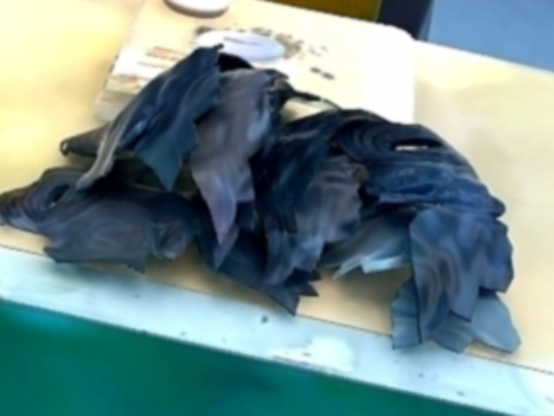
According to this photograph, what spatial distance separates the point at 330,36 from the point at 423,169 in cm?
21.4

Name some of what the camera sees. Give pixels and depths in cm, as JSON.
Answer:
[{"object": "dark jagged sheet", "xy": [465, 253], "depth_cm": 63.5}, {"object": "dark jagged sheets", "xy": [167, 147], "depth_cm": 62.6}]

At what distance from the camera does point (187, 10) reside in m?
0.826

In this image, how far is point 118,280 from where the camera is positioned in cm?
62.8

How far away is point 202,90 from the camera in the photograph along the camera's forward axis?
0.653m

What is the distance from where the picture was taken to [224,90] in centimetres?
66.4

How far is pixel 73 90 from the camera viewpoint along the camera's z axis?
2.519ft

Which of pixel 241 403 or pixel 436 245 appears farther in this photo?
pixel 436 245

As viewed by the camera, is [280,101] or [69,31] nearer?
[280,101]

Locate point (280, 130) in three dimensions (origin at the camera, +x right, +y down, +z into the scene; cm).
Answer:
(0.2, -3.9, 67.4)

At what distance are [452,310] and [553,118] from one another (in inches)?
10.90

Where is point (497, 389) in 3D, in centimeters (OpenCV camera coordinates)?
(10.0, 8.3, 60.9)

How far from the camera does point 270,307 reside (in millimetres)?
629

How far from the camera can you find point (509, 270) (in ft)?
2.117

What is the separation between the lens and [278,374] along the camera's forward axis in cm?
59.5

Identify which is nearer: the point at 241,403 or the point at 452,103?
the point at 241,403

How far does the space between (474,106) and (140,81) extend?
217 millimetres

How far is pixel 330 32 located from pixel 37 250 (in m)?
0.287
